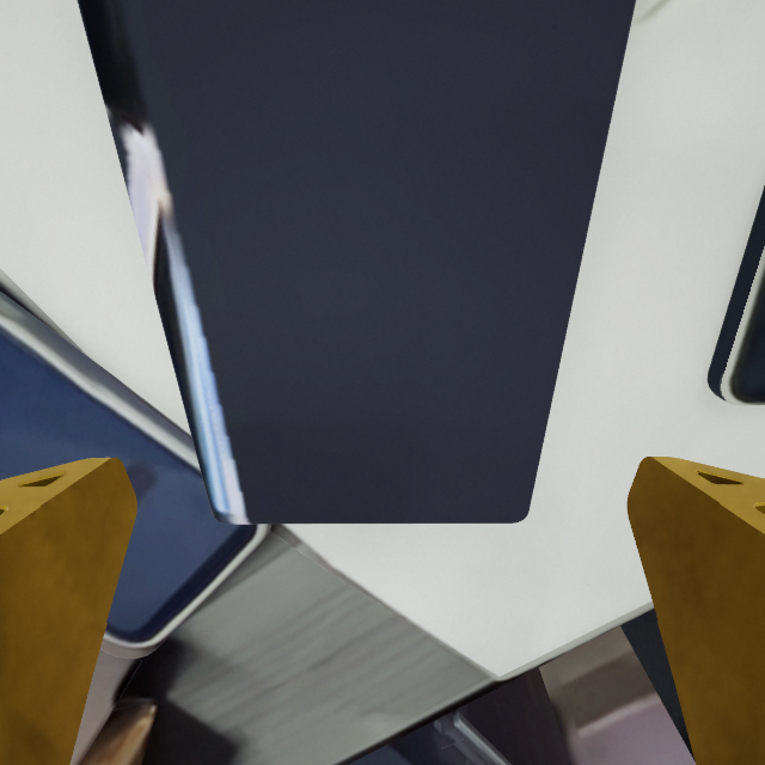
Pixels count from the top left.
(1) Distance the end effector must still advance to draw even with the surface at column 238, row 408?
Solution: 2.1 cm more.
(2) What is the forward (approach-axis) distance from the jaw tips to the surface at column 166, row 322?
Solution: 2.4 cm along the approach axis.
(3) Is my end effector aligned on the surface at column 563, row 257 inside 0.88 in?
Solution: No
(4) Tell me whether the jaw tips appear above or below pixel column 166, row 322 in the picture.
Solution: In the picture, the jaw tips are below pixel column 166, row 322.
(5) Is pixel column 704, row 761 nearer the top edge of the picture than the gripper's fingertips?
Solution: No.
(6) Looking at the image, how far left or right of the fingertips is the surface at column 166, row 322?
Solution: Looks like 4.5 cm to the left.
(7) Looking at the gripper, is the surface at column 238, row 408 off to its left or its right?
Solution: I'd say left.
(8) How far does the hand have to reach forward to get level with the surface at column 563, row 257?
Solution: About 2.8 cm along the axis.
